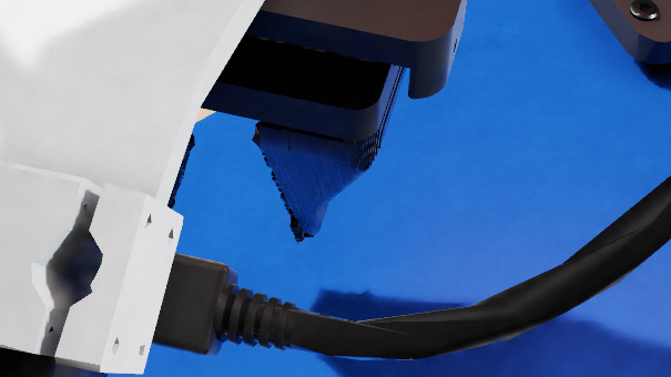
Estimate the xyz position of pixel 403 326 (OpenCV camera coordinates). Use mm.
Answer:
(9, 19, 140)

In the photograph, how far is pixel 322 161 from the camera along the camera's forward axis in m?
0.182

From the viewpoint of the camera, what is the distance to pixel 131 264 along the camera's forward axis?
0.109 meters

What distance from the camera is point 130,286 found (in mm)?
110

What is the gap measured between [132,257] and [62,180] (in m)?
0.011

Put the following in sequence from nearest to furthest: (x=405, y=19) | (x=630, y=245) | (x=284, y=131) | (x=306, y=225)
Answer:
(x=630, y=245)
(x=405, y=19)
(x=284, y=131)
(x=306, y=225)

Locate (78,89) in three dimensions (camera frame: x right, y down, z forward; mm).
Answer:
(-34, -13, 139)

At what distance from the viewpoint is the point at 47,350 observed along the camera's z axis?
11.1 centimetres

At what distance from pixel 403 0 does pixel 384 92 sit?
1.9 centimetres

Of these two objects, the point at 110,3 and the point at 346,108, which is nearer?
the point at 110,3

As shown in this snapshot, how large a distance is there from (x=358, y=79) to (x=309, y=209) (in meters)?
0.055

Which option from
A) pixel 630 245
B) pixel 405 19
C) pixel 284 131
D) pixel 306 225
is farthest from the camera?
pixel 306 225

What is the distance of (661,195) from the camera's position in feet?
0.449

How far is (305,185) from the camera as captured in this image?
0.202 m

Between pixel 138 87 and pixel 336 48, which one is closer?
pixel 138 87

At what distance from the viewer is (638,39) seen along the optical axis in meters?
0.327

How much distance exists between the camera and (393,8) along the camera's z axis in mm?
157

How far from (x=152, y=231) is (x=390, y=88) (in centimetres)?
7.6

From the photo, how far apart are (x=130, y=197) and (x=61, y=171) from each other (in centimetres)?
3.0

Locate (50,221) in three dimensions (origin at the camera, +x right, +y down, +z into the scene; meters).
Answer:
(-0.030, 0.004, 0.110)

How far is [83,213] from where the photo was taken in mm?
113
